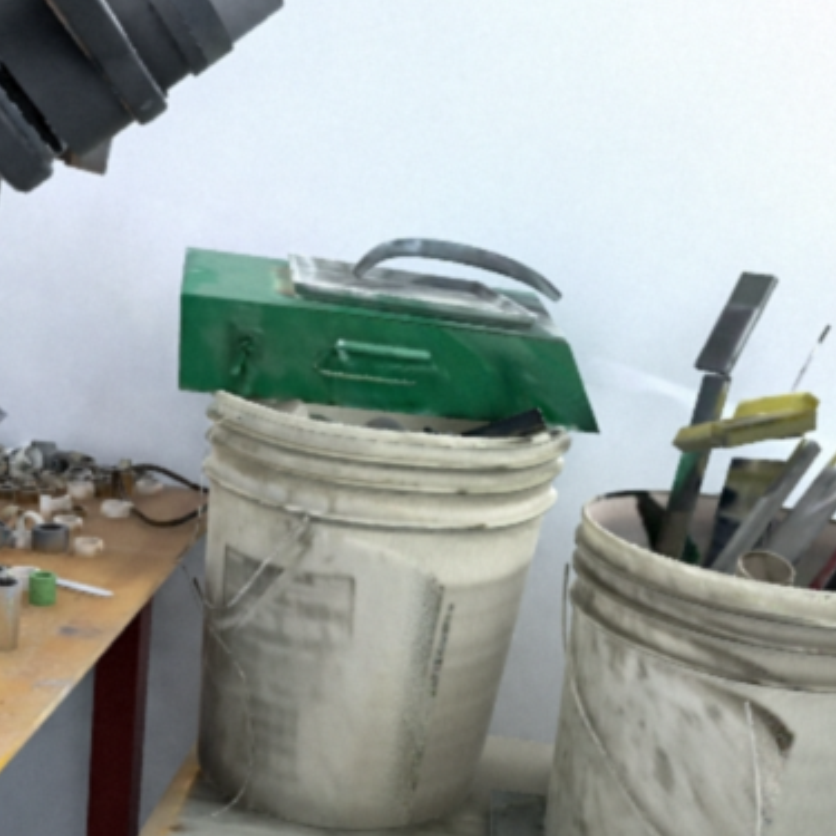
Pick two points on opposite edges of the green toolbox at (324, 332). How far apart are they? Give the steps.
Real size ≈ 34.3 cm
Edge pixels: (180, 318), (575, 359)
Apparent size = sqrt((575 - 180)^2 + (359 - 318)^2) = 397 px
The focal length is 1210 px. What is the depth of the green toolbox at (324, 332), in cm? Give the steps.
Depth = focal length * real size / apparent size = 1210 * 34.3 / 397 = 104.5 cm
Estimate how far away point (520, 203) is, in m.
1.26
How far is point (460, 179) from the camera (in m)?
1.26
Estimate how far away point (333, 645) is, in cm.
102.4
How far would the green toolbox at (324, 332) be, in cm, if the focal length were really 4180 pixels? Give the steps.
Depth = focal length * real size / apparent size = 4180 * 34.3 / 397 = 361.1 cm
